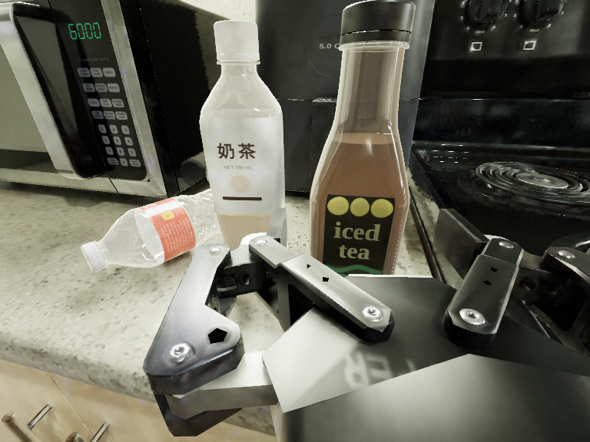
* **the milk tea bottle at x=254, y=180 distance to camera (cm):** 21.0
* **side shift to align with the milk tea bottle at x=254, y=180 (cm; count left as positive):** +7.3
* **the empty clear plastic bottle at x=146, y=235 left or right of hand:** left
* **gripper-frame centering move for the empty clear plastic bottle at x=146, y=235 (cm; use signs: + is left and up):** +18.5, -5.9
